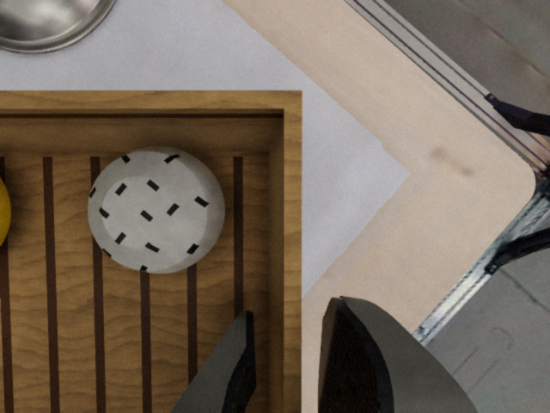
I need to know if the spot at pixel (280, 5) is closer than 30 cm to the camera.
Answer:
yes
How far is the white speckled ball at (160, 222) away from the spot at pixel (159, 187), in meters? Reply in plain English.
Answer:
Between the white speckled ball at (160, 222) and the spot at pixel (159, 187), the distance is 0.011 m.
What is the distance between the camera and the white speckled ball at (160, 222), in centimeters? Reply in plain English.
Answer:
The depth of the white speckled ball at (160, 222) is 7.9 cm.
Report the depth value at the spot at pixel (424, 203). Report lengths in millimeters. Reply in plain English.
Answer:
The range from the camera to the spot at pixel (424, 203) is 217 mm.
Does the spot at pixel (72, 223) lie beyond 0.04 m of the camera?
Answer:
yes
